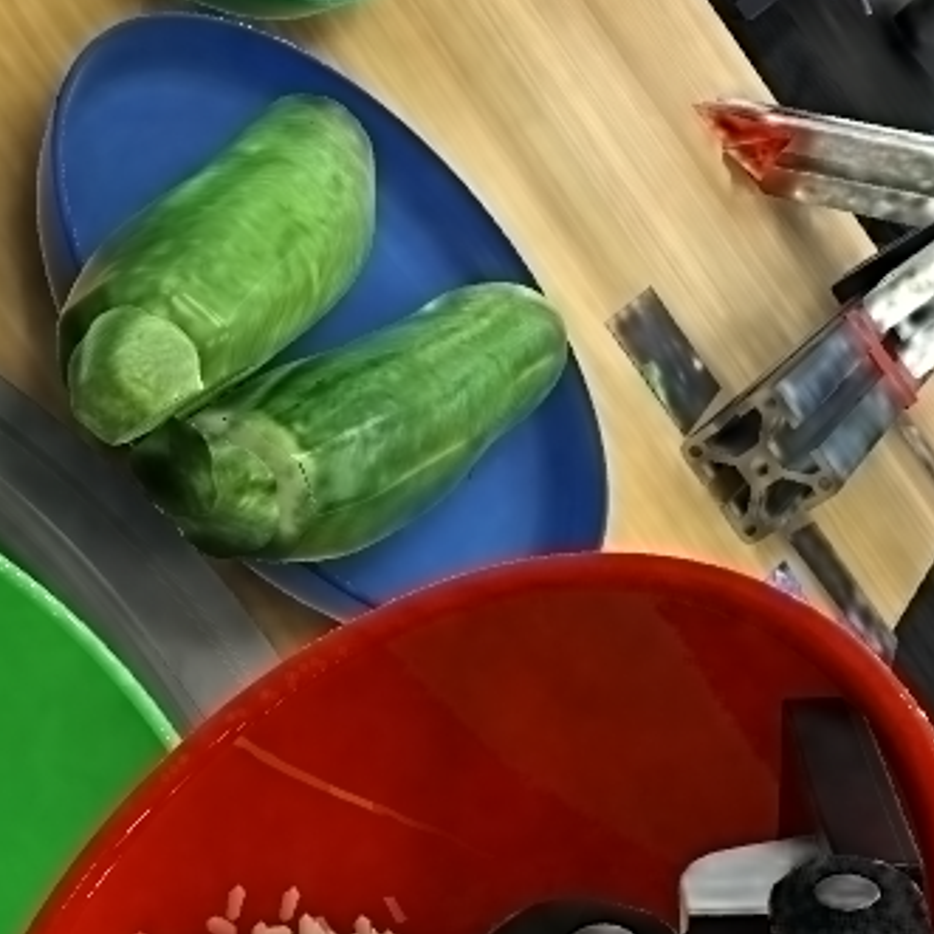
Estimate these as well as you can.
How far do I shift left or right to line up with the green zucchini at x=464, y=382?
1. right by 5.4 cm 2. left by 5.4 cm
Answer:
2
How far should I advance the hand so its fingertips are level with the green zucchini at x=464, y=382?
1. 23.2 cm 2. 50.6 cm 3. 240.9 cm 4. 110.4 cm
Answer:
1
